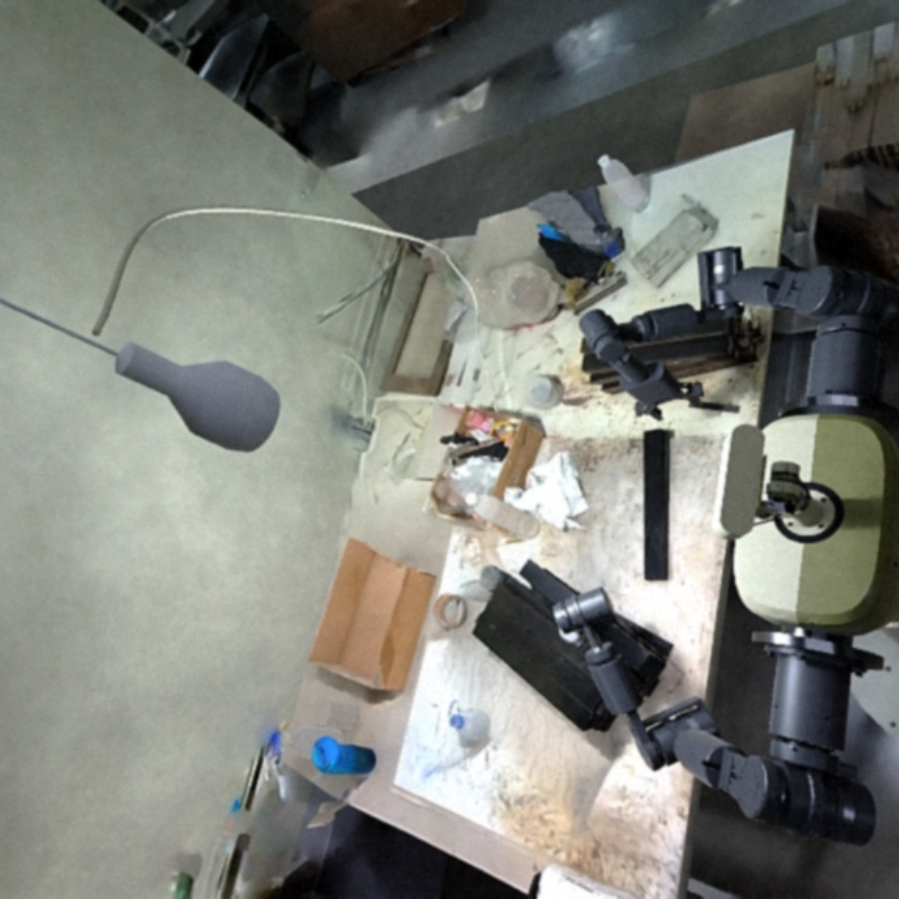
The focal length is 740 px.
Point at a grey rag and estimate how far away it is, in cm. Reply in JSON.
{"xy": [561, 211], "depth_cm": 239.7}
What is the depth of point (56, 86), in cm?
200.6
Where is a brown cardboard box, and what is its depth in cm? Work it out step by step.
Pixel: (364, 626)
Opposite edges: (354, 680), (394, 559)
Span in the image = sqrt((394 - 354)**2 + (680 - 559)**2) = 127 px
True span ~ 40.8 cm
Distance = focal length * true span / span in the image = 740 * 40.8 / 127 = 237.7 cm
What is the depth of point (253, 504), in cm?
242.2
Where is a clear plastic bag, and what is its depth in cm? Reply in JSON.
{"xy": [495, 294], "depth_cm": 231.5}
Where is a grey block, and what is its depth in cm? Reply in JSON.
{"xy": [670, 258], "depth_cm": 204.5}
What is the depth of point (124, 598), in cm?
212.5
